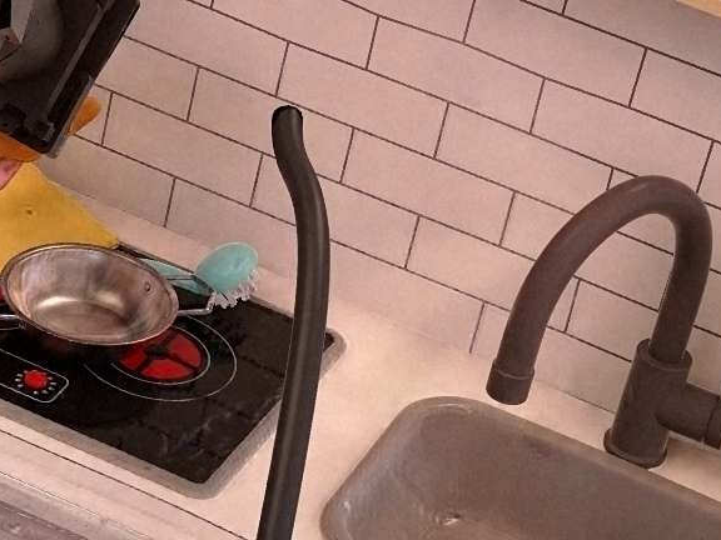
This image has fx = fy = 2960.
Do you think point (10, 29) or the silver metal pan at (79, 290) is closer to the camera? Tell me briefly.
Going with point (10, 29).

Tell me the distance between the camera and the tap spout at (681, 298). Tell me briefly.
The tap spout at (681, 298) sits about 1.60 m away.

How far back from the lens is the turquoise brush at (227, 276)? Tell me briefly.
Maybe 1.67 m.

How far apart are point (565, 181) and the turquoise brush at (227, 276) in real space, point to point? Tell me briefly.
Estimated: 0.20 m.

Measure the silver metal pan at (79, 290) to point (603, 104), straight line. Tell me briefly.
approx 0.31 m

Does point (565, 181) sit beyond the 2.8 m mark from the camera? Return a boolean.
false

